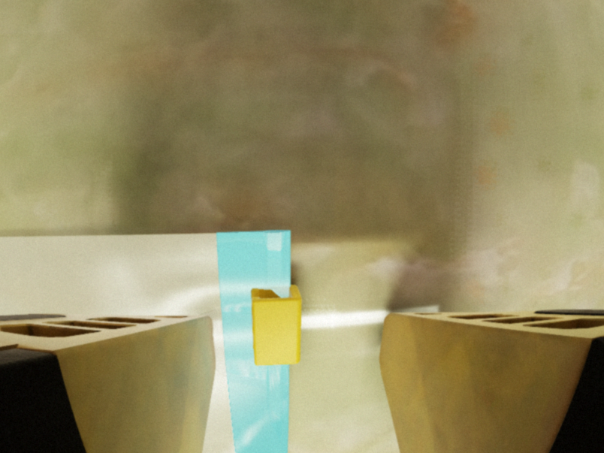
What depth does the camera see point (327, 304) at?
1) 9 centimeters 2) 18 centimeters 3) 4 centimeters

1

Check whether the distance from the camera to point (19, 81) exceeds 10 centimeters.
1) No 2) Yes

1

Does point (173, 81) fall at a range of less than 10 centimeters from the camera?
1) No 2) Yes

2

